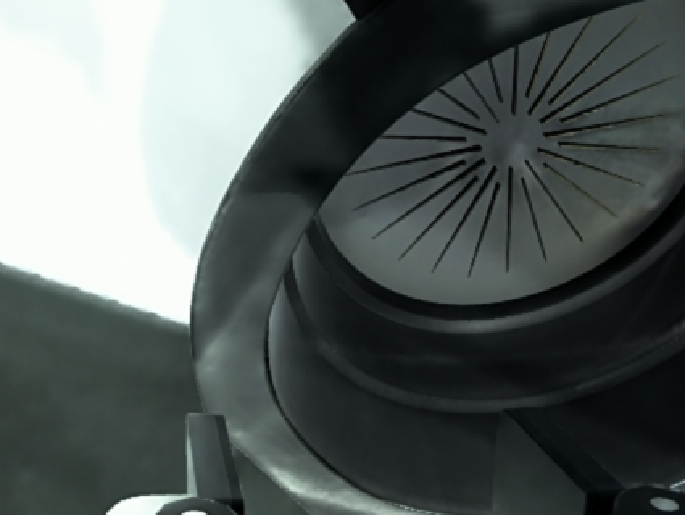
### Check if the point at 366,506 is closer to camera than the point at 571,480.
no

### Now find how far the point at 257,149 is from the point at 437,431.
13.8 cm

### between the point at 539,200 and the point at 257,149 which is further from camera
the point at 539,200

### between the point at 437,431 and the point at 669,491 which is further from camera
the point at 437,431

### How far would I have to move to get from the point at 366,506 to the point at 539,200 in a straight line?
10.9 cm

